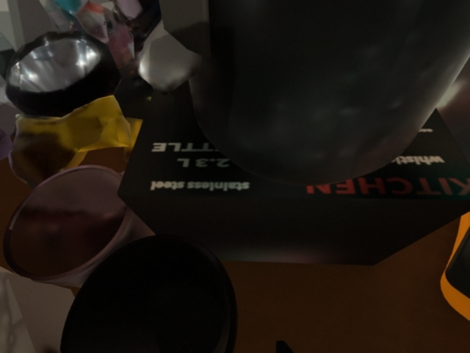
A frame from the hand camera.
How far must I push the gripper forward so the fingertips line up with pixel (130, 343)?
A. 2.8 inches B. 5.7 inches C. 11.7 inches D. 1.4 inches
A
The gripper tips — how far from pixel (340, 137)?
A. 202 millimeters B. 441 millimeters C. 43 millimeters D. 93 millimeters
D
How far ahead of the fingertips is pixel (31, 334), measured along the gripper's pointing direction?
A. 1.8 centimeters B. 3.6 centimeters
A
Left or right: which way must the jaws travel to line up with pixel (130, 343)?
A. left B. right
A
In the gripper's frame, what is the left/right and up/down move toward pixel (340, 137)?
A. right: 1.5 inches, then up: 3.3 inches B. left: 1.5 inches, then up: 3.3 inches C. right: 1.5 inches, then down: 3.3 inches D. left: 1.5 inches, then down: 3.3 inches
A
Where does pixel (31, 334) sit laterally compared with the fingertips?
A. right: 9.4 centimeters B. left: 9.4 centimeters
B
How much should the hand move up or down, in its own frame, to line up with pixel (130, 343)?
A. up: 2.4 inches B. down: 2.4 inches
B
